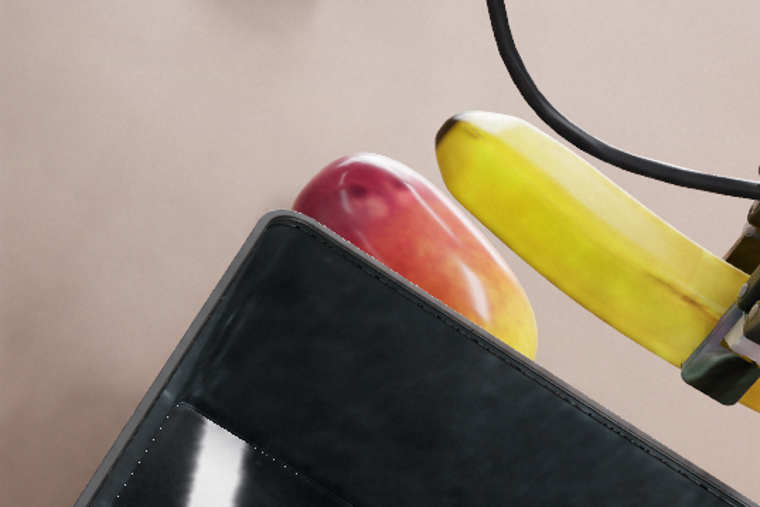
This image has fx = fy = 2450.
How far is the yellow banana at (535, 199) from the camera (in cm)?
82.4
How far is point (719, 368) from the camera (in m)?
0.81
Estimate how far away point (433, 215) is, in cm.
101.8
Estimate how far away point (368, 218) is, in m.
1.01
